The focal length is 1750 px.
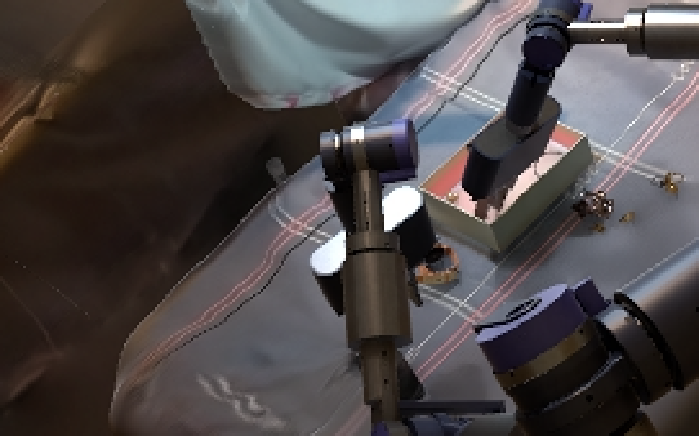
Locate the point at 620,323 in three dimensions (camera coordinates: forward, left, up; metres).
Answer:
(1.498, -0.232, -0.091)

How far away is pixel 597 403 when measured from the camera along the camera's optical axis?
57.94 inches

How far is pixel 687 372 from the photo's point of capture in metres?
1.500

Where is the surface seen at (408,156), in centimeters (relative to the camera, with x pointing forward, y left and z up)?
(194.1, -6.6, 6.9)

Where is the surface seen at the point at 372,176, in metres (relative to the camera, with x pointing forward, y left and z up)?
(1.953, -0.026, 0.046)

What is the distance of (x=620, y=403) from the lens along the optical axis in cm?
148.6

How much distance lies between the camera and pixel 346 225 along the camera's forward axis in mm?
2056

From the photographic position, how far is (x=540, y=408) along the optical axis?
1485 millimetres

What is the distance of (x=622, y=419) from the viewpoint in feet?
4.865

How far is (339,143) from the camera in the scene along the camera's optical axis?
1.965 m

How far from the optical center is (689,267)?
4.956 ft

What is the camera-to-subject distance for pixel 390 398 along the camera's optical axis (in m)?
1.872
